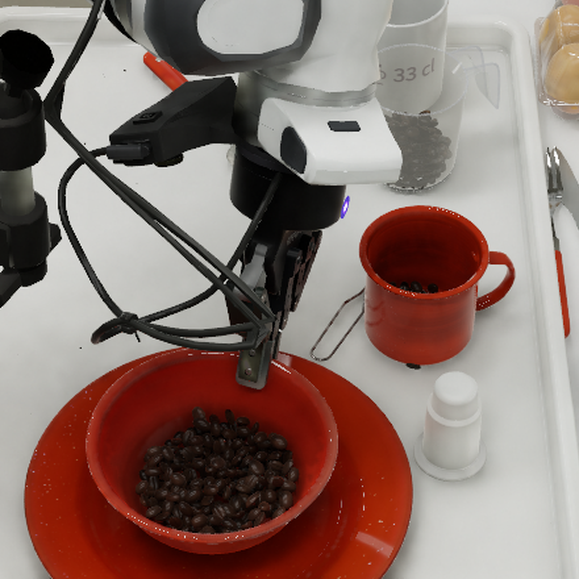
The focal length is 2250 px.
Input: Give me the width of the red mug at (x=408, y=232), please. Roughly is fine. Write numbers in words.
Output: ten centimetres
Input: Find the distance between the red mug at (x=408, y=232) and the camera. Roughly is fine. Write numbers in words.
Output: one hundred sixty-two centimetres
